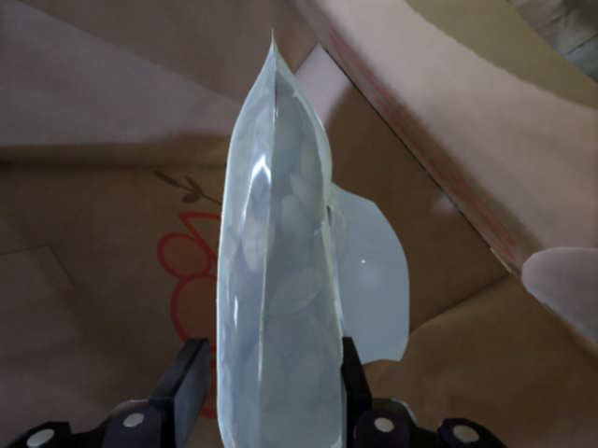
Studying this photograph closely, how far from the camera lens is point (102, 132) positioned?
0.191 m

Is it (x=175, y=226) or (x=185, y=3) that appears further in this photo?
(x=175, y=226)

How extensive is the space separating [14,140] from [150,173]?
4.36 inches

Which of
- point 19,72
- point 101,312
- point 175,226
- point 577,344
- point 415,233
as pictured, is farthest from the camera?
point 415,233

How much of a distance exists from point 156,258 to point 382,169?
0.234 metres

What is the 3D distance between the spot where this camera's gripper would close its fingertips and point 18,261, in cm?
11.3

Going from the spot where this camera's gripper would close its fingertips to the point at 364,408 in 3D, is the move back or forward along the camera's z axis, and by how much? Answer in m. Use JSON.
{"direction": "back", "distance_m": 0.040}

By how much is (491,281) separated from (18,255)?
357 millimetres

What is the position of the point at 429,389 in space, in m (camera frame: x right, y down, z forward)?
(0.075, 0.096, 0.189)

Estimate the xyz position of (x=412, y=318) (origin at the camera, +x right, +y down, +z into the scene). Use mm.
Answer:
(120, 100, 347)

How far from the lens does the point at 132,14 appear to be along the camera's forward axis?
0.481ft

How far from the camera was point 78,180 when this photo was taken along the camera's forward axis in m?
0.194

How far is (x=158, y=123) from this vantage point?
219 millimetres

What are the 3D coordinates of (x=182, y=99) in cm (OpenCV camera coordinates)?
(-7.5, -8.0, 21.1)

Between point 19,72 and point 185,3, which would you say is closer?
point 19,72

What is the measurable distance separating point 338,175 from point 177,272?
8.09 inches

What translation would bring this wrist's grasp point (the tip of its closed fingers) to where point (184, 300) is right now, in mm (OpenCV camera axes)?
(-60, -6, 69)

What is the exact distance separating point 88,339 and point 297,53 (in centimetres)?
30.3

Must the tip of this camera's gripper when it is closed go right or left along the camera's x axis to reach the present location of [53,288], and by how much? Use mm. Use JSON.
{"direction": "left", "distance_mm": 96}

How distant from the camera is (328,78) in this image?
13.67 inches

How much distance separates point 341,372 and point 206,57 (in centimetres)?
19.4

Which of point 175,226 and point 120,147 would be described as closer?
point 120,147

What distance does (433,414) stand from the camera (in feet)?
0.548

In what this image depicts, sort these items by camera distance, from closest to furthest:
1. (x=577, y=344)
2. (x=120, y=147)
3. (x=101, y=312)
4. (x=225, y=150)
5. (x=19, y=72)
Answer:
(x=19, y=72), (x=101, y=312), (x=577, y=344), (x=120, y=147), (x=225, y=150)

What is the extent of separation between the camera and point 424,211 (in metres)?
0.331

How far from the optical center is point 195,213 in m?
0.277

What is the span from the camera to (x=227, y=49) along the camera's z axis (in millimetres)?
220
